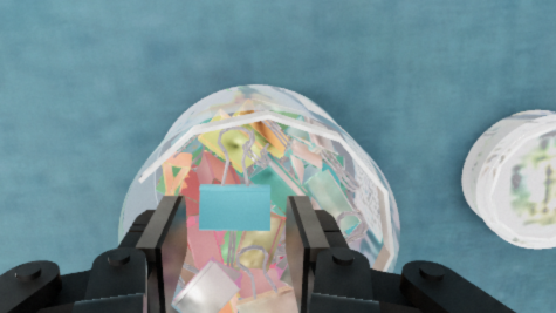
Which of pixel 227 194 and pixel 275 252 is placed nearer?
pixel 227 194

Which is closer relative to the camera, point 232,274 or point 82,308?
point 82,308

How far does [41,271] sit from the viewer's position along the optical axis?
85 millimetres

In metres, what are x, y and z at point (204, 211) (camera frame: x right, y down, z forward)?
(-0.026, 0.019, 0.139)

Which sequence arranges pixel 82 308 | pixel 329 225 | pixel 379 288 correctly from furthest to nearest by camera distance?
1. pixel 329 225
2. pixel 379 288
3. pixel 82 308

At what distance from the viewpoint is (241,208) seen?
0.140m

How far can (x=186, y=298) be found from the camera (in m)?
0.152

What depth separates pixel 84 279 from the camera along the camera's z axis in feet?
0.298

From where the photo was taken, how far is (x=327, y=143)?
0.178m

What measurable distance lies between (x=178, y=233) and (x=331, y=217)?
0.048 m

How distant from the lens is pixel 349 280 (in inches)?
3.43

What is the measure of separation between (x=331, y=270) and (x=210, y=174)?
7.4cm

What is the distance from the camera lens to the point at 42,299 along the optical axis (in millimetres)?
80

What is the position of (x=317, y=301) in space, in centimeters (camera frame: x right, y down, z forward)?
(0.7, 2.6, 7.2)

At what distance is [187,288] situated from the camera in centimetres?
15.1

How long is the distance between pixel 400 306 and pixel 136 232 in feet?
0.239

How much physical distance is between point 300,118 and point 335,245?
69 mm
